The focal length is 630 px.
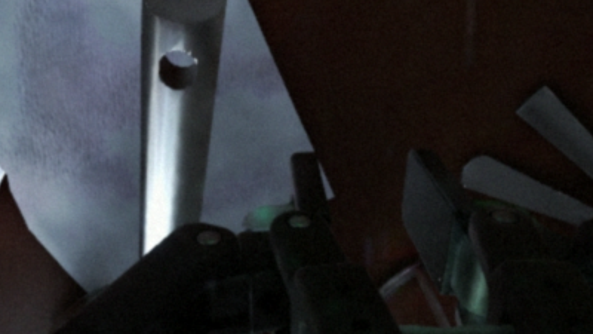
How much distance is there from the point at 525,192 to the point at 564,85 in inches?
2.10

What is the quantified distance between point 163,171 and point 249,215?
0.068 metres

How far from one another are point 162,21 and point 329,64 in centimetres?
13.3

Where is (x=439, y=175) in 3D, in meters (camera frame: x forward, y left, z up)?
(0.151, -0.033, -0.002)

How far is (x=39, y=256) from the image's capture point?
1.041 ft

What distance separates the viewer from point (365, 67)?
292 mm

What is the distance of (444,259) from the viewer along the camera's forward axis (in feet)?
0.463

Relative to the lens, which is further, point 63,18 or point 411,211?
point 63,18

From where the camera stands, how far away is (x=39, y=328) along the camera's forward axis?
33.6cm

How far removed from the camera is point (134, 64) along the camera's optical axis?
27.8 cm

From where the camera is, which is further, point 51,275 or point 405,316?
point 405,316

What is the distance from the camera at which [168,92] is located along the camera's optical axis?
180 mm

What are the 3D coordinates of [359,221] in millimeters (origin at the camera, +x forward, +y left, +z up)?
(325, -32, -28)

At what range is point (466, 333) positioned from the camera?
100 millimetres

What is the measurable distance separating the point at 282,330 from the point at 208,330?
1.7 centimetres

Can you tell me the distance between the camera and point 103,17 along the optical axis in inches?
10.55

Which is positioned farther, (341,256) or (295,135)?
(295,135)
